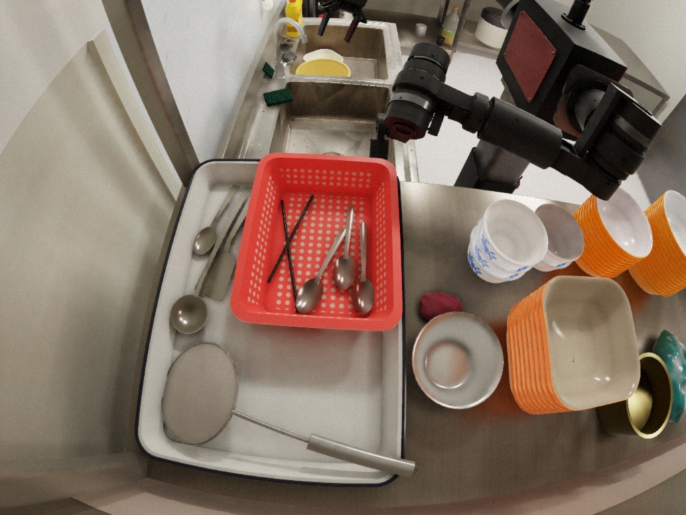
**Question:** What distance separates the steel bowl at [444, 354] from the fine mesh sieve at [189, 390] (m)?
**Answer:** 0.370 meters.

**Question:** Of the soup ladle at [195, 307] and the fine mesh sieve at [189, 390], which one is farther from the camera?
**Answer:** The soup ladle.

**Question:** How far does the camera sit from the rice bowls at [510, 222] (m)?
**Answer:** 0.503 meters.

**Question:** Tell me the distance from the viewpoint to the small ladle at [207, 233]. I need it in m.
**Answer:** 0.546 meters.

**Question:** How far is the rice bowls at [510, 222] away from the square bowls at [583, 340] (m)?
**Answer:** 0.220 meters.

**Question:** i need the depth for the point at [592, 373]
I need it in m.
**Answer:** 0.374 meters.

